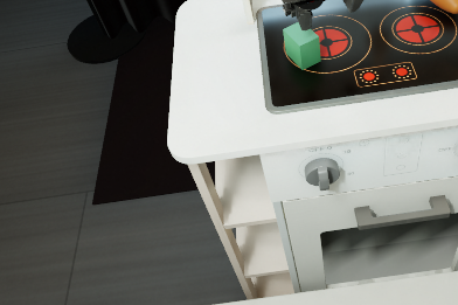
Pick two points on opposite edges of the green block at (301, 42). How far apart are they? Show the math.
Physical size ~ 5.2 cm
Edges: (293, 24), (311, 65)
Size in pixels = sqrt((311 - 293)**2 + (65 - 24)**2) = 45 px
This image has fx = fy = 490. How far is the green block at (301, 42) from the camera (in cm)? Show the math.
Depth = focal length * physical size / size in pixels = 490 * 5.2 / 45 = 56.6 cm
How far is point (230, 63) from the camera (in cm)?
61.0
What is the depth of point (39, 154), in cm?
129.6
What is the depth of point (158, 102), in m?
1.36
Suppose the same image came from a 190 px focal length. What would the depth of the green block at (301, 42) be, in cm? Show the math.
Depth = focal length * physical size / size in pixels = 190 * 5.2 / 45 = 22.0 cm
